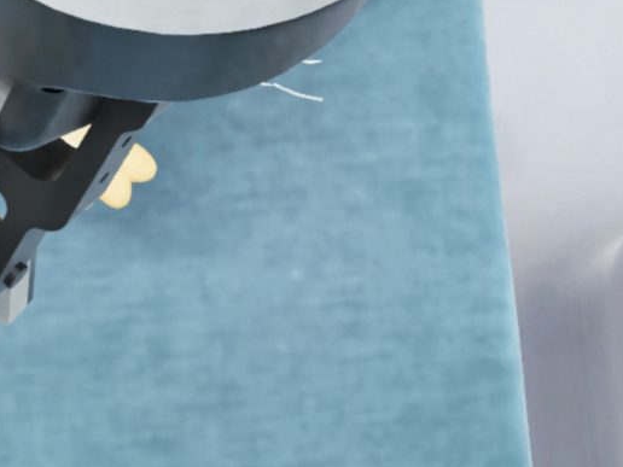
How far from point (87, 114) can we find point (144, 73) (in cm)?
5.0

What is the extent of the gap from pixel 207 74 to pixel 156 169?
283mm

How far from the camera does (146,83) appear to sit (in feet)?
1.44

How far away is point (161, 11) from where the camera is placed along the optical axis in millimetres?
394

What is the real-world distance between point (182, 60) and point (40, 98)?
35 millimetres

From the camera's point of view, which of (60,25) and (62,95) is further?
(62,95)

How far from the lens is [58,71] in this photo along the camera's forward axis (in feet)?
1.45

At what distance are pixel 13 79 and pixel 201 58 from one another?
0.04 metres

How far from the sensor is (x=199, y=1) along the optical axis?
1.282 ft

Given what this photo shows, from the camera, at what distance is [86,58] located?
43.3 cm

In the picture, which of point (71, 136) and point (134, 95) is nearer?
point (134, 95)

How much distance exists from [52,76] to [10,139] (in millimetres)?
23

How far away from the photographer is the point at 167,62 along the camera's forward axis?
43.1 cm

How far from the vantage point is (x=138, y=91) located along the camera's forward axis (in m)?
0.44

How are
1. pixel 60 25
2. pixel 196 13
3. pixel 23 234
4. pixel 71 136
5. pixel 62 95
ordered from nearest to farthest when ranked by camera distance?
pixel 196 13
pixel 60 25
pixel 62 95
pixel 23 234
pixel 71 136

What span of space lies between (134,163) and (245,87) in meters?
0.27

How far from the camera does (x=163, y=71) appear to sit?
434mm

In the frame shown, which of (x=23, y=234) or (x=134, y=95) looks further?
(x=23, y=234)

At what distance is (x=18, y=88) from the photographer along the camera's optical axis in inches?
17.95

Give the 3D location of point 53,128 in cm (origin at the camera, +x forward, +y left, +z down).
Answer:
(47.0, 4.0, -1.6)

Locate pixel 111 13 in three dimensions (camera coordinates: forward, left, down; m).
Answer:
(0.397, 0.026, -0.028)

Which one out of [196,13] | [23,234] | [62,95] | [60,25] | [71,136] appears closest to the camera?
[196,13]

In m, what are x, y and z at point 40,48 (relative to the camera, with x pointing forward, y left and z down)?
(0.437, 0.039, -0.026)
